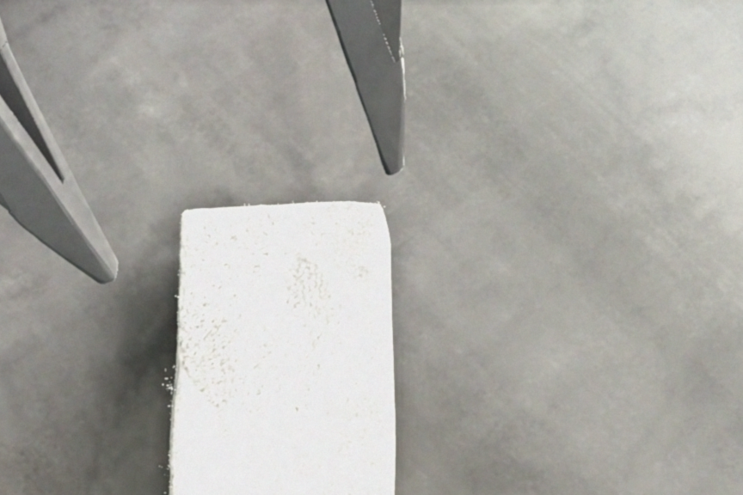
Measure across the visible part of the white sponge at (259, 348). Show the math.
Real size ≈ 5.9 cm
Edges: (177, 348), (391, 348)
Apparent size = 391 − 177 = 214 px
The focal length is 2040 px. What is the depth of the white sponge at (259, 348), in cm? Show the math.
Distance = focal length × real size ÷ apparent size = 2040 × 5.9 ÷ 214 = 56.2 cm
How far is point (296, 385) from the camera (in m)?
0.55
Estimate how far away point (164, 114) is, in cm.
62.5
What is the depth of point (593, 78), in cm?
61.2
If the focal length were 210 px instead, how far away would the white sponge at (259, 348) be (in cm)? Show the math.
Distance = focal length × real size ÷ apparent size = 210 × 5.9 ÷ 214 = 5.8 cm
